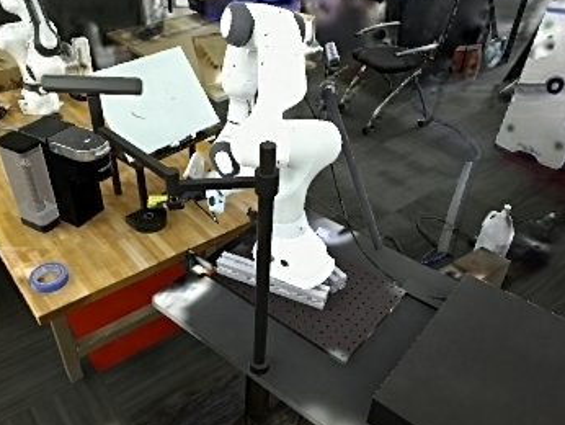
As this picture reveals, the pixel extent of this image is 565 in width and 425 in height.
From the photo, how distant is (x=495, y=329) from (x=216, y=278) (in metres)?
0.690

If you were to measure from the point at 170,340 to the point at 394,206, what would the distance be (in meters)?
1.594

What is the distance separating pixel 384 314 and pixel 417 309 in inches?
3.88

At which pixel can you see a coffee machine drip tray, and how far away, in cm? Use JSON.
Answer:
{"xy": [141, 218], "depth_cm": 165.6}

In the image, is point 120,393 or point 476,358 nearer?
point 476,358

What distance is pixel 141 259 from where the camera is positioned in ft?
5.045

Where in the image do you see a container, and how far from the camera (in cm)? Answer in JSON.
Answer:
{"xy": [18, 141], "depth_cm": 146.2}

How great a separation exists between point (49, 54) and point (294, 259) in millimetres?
1330

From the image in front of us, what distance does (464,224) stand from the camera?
3.019m

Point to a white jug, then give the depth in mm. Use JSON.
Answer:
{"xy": [497, 226], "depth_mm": 2617}

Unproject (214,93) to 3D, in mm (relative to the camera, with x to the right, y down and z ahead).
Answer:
(-314, -544, 2360)

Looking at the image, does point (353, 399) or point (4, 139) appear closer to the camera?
point (353, 399)

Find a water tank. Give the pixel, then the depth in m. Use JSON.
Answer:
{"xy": [28, 196], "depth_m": 1.530}

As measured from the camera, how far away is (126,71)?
1658 millimetres

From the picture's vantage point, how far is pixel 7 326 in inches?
87.29

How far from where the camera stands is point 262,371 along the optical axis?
44.70 inches

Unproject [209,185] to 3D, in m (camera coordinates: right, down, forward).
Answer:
(-0.120, -0.044, 0.843)

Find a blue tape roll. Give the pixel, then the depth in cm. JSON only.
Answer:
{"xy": [35, 273], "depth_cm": 142.5}

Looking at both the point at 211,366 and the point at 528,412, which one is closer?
the point at 528,412

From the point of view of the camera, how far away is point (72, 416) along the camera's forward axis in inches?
74.49

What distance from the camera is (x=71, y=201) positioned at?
1.580 metres

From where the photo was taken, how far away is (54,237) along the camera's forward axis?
159.5 cm
